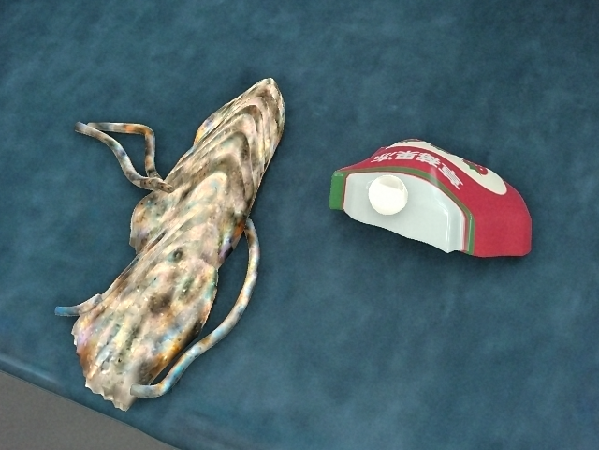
the camera and point (456, 39) less than 1500 mm apart?
(a) Yes
(b) No
(a)
Give me the depth of point (555, 248).
(a) 541 mm
(b) 1186 mm
(a)
I'd like the distance from the camera to point (433, 91).
(a) 362 mm
(b) 1614 mm
(c) 596 mm
(d) 980 mm
(c)
What distance separates point (94, 193) from point (10, 208)?
(a) 31 mm
(b) 18 mm
(c) 90 mm
(d) 53 mm
(d)
Give me the range from the camera to point (165, 354).
(a) 543 mm
(b) 355 mm
(c) 233 mm
(a)
What's the distance from my viewpoint to point (94, 193)?
(a) 986 mm
(b) 225 mm
(c) 603 mm
(d) 369 mm
(c)
